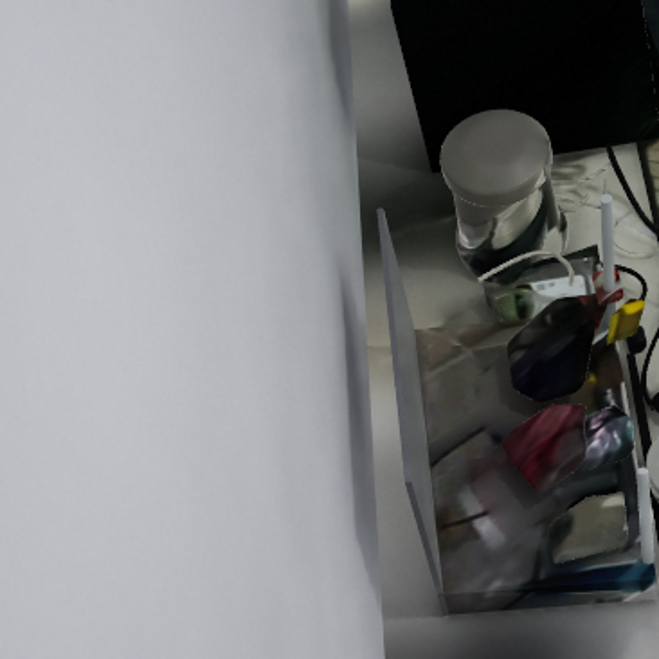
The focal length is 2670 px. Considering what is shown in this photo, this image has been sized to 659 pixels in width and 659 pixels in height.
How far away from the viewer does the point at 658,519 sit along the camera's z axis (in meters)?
3.18

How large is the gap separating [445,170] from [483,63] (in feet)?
0.55

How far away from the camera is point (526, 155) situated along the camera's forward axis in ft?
10.86

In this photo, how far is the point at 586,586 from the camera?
10.178 ft

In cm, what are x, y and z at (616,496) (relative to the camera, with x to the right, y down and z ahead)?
(34.0, 19.7, 314.3)

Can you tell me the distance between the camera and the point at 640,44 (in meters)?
3.39

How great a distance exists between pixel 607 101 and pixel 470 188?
0.916 feet

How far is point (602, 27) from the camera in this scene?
336.6 cm

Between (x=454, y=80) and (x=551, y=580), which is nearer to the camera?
(x=551, y=580)

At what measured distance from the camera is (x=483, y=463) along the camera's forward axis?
3226 mm

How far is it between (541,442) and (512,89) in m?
0.53

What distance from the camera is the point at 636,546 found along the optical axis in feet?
10.22

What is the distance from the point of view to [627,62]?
3.42 meters

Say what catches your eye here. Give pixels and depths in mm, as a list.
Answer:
- cylindrical container (501, 222): 3352 mm

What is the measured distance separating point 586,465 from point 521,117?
472 mm

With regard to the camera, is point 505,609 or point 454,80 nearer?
point 505,609

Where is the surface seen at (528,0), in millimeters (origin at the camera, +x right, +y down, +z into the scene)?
(247, -408, 3323)

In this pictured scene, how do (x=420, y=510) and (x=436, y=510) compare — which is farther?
(x=436, y=510)
